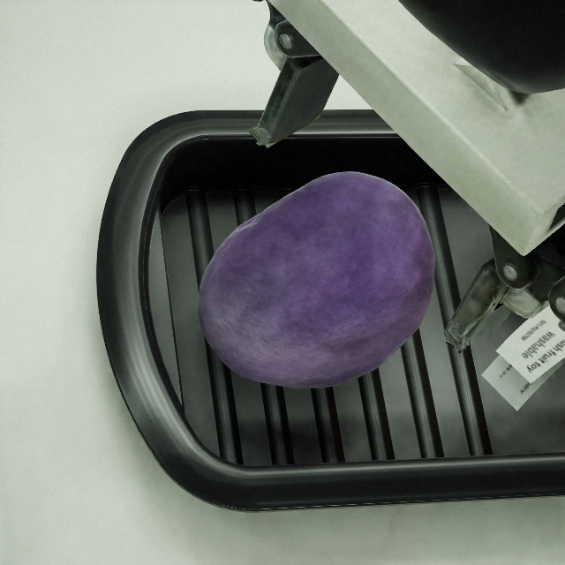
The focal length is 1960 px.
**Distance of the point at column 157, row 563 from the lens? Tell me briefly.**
Roughly 63.3 centimeters from the viewpoint.

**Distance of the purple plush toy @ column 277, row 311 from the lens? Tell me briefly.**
Roughly 61.0 centimeters from the viewpoint.

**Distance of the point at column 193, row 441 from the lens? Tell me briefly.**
Roughly 62.2 centimeters from the viewpoint.

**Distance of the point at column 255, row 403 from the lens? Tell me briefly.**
Roughly 66.5 centimeters from the viewpoint.

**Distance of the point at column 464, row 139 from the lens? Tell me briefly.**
Roughly 40.7 centimeters from the viewpoint.

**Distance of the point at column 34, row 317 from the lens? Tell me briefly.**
Roughly 66.9 centimeters from the viewpoint.

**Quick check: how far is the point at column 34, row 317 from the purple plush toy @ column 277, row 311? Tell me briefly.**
Approximately 10.2 centimeters.

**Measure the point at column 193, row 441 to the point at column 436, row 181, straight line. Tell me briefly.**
About 16.0 centimeters apart.

